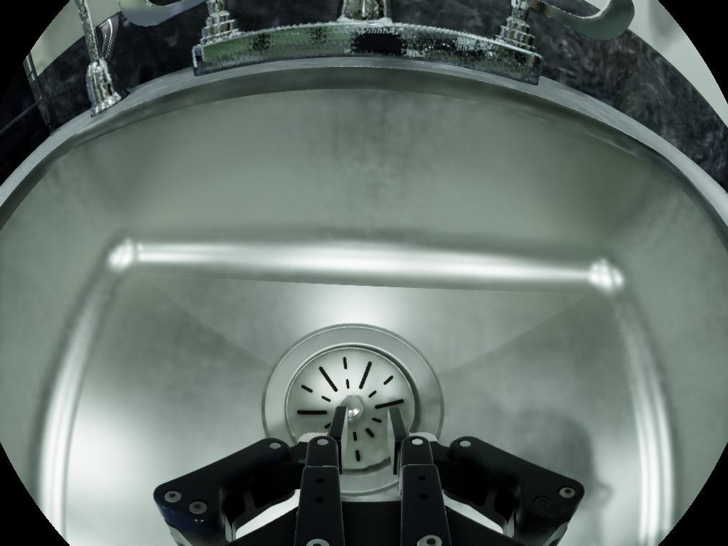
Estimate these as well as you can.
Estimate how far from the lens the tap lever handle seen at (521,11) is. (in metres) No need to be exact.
Approximately 0.10 metres.
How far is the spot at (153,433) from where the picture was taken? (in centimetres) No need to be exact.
Roughly 13 centimetres.
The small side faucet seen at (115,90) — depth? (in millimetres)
I'd estimate 131 millimetres.
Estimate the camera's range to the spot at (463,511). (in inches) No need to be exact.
About 5 inches.
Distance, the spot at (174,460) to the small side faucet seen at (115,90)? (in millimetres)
roughly 296 millimetres
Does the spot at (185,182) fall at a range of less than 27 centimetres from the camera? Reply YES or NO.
YES
